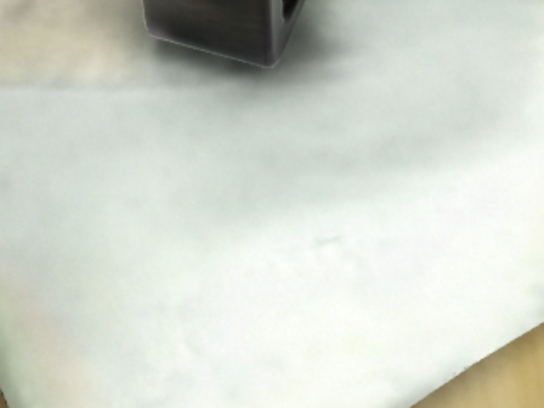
Q: How far is the spot at 11,396 from where the picture was taken in cm?
A: 45.7
Q: distance camera the spot at 436,226
Report lengths in cm.
A: 47.9
Q: What's the camera's distance to the spot at 342,226 in cm?
A: 48.0
Q: What's the distance to the spot at 220,170 from the camera position in cm?
A: 48.7
Q: How far is the spot at 85,379 from where the picture was taken in cm?
A: 46.1
